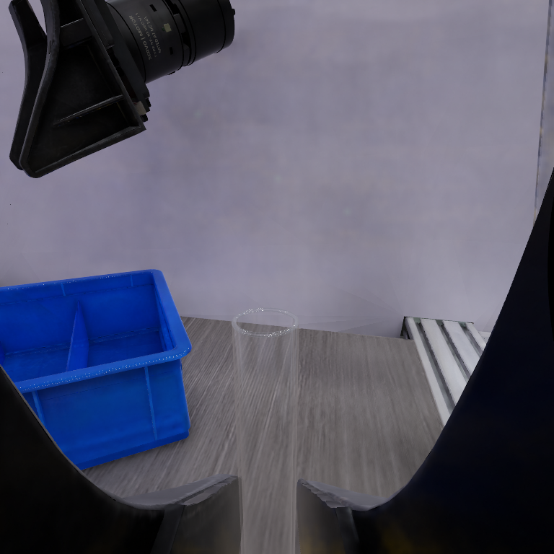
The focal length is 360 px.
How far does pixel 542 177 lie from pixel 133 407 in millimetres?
292

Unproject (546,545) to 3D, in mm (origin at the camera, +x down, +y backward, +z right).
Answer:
(11, -15, 11)

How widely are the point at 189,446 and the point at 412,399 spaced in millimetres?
214

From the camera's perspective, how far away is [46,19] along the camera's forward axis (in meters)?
0.214

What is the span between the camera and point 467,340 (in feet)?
1.507

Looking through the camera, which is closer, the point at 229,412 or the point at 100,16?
the point at 100,16

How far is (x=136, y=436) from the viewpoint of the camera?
280mm

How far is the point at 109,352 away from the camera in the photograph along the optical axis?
16.13 inches

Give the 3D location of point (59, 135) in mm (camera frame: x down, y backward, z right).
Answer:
(-93, -236, -143)

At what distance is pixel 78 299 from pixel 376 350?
349 millimetres

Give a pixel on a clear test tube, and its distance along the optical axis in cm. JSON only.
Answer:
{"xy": [275, 516], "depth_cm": 8.7}

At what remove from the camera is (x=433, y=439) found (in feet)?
1.005

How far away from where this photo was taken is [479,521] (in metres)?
0.019

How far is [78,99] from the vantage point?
0.236 metres

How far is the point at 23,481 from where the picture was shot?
2.0 cm

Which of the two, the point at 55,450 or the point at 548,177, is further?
the point at 548,177

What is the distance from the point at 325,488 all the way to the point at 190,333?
0.407m

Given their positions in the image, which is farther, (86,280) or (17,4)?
(86,280)
